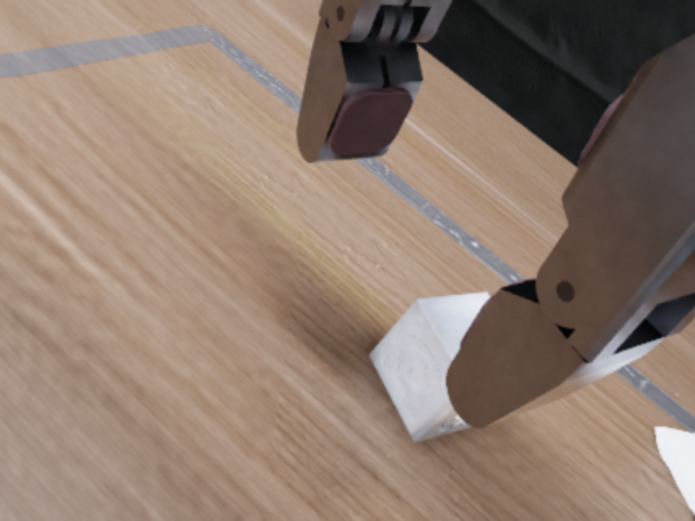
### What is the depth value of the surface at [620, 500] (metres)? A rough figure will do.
0.35 meters.

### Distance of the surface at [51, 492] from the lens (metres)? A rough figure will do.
0.22 meters.

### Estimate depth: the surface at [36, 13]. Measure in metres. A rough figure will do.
0.40 meters.

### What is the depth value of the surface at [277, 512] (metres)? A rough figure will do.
0.25 meters.

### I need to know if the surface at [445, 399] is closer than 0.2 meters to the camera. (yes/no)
No.

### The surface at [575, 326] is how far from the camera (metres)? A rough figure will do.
0.14 meters.

